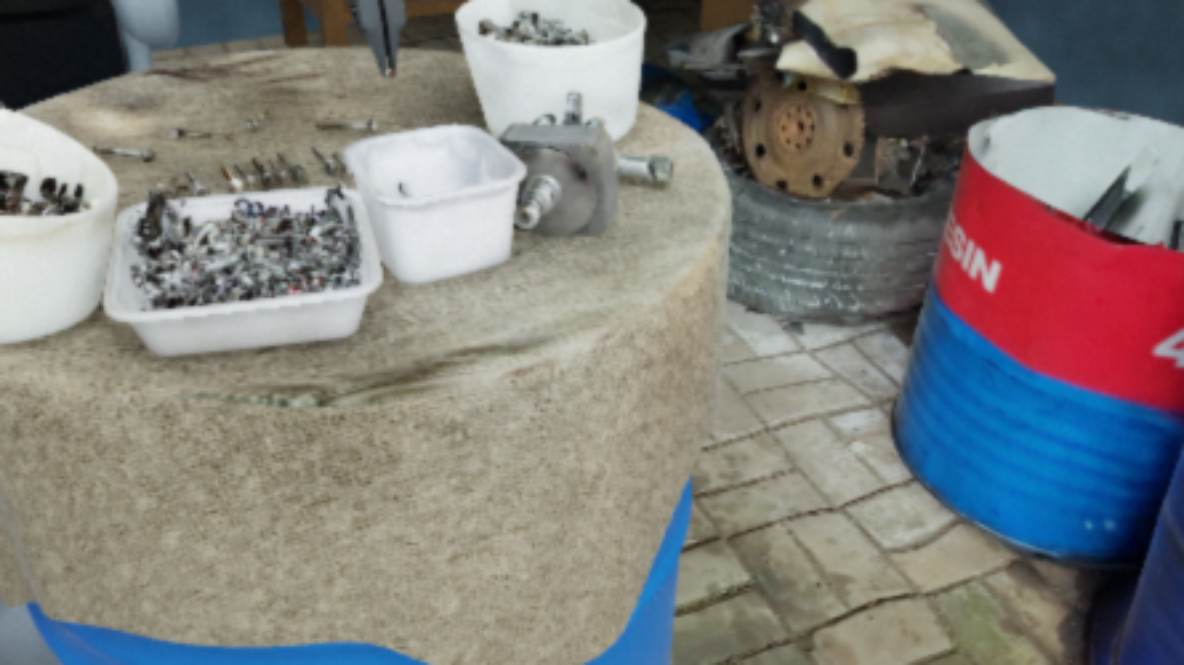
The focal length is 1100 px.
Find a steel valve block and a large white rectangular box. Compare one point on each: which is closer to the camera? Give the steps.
Steel valve block: pixel (570, 187), depth ≈ 76.1 cm
Large white rectangular box: pixel (270, 331), depth ≈ 62.7 cm
Depths: 62.7 < 76.1
Closer to the camera: large white rectangular box
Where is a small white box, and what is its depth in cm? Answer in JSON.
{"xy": [445, 243], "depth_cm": 71.1}
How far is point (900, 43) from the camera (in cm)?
201.5
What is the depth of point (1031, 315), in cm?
164.7
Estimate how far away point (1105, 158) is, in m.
2.029
